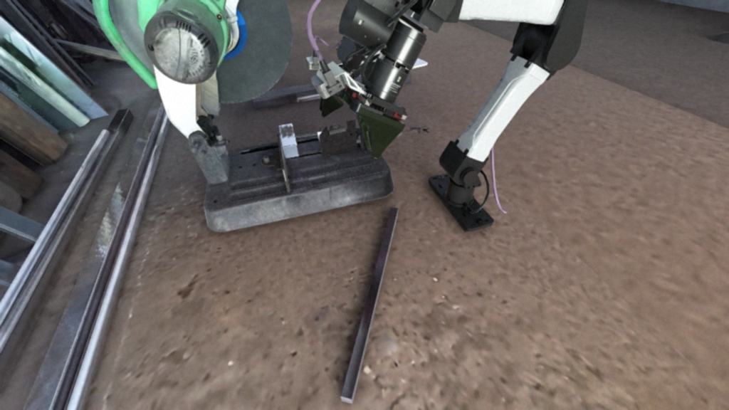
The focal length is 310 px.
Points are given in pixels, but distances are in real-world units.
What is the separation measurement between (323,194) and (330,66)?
0.32 meters

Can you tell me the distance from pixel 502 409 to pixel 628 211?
0.59m

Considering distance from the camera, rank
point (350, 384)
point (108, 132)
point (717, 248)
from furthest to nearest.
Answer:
point (108, 132) → point (717, 248) → point (350, 384)

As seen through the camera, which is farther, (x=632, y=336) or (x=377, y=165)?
(x=377, y=165)

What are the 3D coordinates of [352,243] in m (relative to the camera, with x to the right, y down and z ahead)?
(-0.026, 0.086, 0.688)

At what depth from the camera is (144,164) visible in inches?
35.88

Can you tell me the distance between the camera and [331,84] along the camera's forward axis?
17.43 inches

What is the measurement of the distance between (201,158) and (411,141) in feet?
2.01

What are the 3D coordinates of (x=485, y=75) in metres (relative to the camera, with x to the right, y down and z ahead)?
(0.553, -0.592, 1.395)

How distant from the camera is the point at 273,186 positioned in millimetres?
740

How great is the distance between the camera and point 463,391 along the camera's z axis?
1.523ft

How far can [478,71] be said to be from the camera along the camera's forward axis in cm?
143.0

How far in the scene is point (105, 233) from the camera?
0.68 metres

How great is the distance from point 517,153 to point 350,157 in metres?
0.51

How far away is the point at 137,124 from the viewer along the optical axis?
3.774ft

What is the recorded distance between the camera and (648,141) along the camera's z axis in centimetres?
95.1

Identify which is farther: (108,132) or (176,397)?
(108,132)
